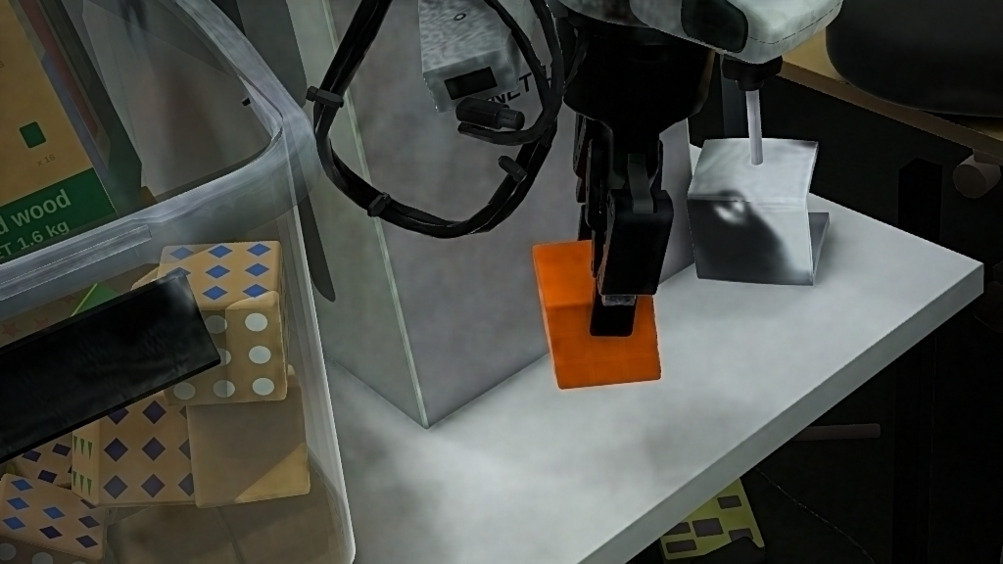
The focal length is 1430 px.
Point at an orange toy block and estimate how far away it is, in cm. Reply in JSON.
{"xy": [558, 264], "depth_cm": 74.7}
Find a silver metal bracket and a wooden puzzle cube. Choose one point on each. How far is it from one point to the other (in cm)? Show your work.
Silver metal bracket: pixel (747, 220), depth: about 91.1 cm
Wooden puzzle cube: pixel (255, 327), depth: about 63.8 cm
Gap across the image: about 27.4 cm
Depth gap = 91.1 - 63.8 = 27.3 cm
Distance = sqrt(gap across the image^2 + depth gap^2) = sqrt(27.4^2 + 27.3^2) = 38.7 cm
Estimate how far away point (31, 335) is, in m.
0.585
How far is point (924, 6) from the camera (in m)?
0.894
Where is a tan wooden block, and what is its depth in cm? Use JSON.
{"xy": [290, 469], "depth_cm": 69.6}
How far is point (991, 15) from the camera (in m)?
0.872
